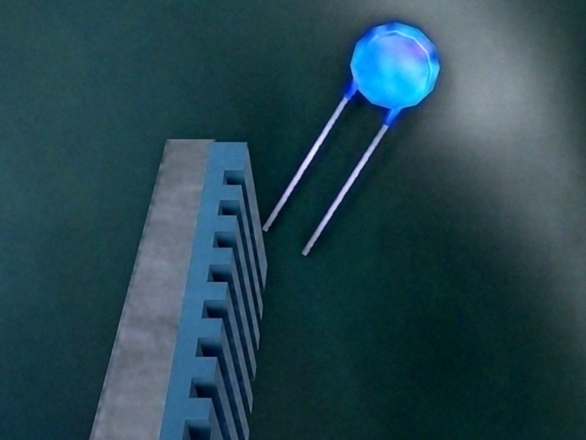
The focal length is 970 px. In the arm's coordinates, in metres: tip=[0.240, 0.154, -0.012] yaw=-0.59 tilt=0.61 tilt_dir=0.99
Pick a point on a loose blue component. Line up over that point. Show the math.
Loose blue component: at (386, 75)
Going straight down, the gripper lands at: (434, 141)
Gap right in the picture: about -0.007 m
Gap up in the picture: about 0.011 m
Picture right, in the arm's axes = (cos(yaw), sin(yaw)) = (cos(-0.59), sin(-0.59)) = (0.831, -0.556)
Picture up, in the arm's axes = (-sin(yaw), cos(yaw)) = (0.556, 0.831)
Move = gap right * picture right + gap up * picture up = -0.007 * (0.831, -0.556) + 0.011 * (0.556, 0.831) = (0.000, 0.013) m
Goal = tip + move = (0.240, 0.154) + (0.000, 0.013) = (0.240, 0.167) m
Length of the move = sqrt(0.000^2 + 0.013^2) = 0.013 m
Lined up already (within 0.02 m)? 0.013 < 0.02, so yes
